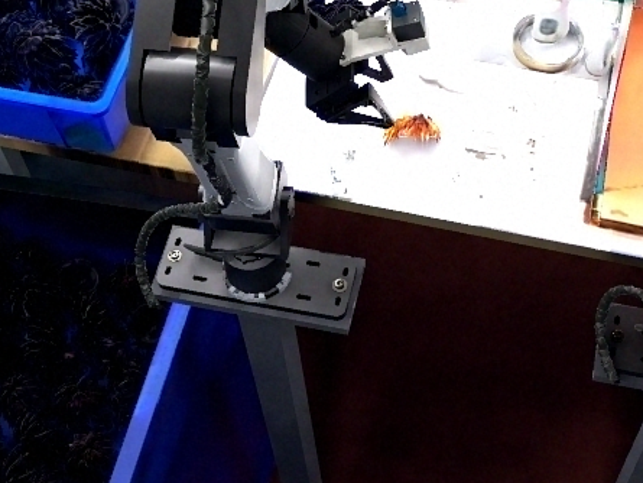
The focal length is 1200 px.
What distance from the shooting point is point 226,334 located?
61.60 inches

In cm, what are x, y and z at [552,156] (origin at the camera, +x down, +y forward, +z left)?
(-9.4, 132.0, -25.7)

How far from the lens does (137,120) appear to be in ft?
2.955

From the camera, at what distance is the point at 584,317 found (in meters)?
2.046

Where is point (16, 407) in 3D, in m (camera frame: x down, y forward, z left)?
(0.193, 1.422, 0.355)

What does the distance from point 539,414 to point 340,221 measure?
1.651 ft

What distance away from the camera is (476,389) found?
6.528 feet

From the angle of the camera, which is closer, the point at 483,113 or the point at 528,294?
the point at 483,113

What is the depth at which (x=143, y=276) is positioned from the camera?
1.207m

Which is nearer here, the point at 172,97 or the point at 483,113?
the point at 172,97

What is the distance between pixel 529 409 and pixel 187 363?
0.724 meters

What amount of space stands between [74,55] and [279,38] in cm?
31.2

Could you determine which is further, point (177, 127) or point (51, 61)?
point (51, 61)

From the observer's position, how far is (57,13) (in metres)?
1.401

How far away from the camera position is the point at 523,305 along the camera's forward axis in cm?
206.4

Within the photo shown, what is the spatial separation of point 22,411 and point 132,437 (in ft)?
0.670

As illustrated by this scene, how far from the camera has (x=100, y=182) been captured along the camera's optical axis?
2247mm
